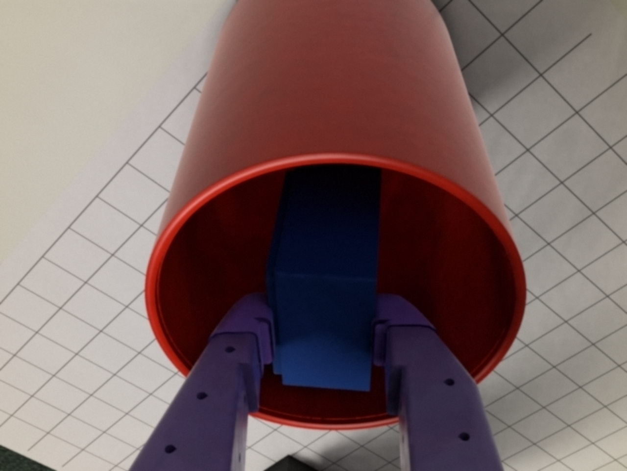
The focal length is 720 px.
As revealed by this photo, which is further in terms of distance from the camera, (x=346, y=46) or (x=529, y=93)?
(x=529, y=93)

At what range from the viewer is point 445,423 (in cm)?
10.5

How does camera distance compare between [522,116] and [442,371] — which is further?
[522,116]

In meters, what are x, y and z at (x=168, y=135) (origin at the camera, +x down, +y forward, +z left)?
(-0.030, 0.215, 0.044)

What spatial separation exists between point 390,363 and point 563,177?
13.1 cm

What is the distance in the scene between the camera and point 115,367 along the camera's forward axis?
28.1 cm

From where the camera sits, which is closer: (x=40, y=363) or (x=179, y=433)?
(x=179, y=433)

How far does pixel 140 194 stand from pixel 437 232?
0.336ft

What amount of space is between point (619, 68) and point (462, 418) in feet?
0.441

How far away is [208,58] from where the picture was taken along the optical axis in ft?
0.655

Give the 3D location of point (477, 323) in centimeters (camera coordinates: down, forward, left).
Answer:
(1.7, 14.2, -3.3)

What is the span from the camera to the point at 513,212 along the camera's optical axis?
23.0 cm

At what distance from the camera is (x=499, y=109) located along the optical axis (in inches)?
8.18

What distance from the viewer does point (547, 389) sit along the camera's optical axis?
0.284m

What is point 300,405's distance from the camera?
0.489 feet

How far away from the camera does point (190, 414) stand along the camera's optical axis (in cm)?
10.7

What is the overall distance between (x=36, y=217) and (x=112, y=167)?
35 millimetres
